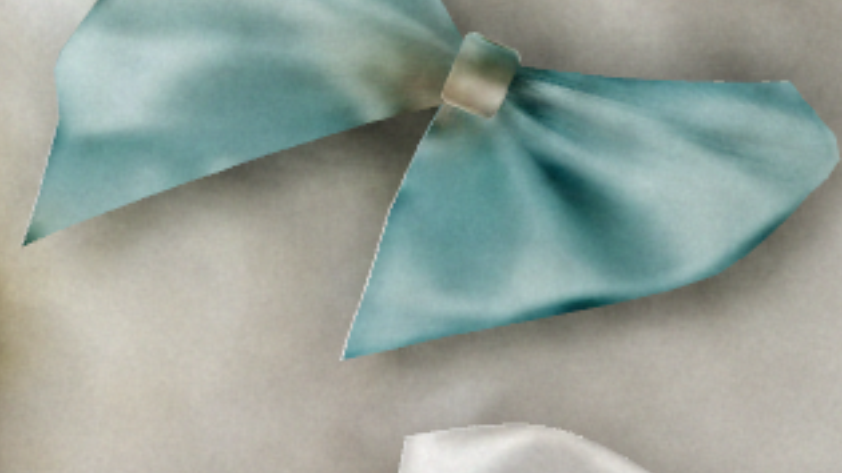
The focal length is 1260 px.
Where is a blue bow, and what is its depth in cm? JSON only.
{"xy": [148, 73], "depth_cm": 9.8}
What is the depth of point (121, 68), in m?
0.098
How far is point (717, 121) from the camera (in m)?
0.096
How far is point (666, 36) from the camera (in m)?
0.105
